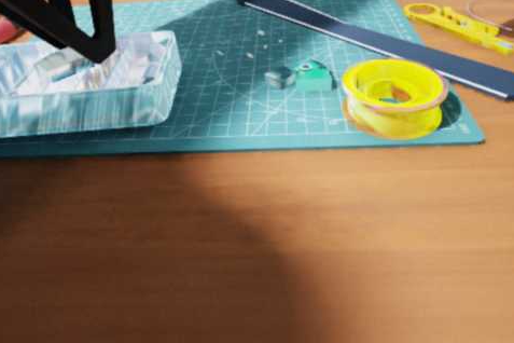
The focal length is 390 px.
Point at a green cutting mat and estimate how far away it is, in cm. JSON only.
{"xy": [293, 121], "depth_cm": 20.1}
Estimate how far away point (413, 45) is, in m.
0.250
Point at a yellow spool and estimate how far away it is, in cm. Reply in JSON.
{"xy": [422, 105], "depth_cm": 17.4}
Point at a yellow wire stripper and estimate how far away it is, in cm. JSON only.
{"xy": [452, 22], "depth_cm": 27.5}
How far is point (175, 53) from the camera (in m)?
0.242
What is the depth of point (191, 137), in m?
0.198
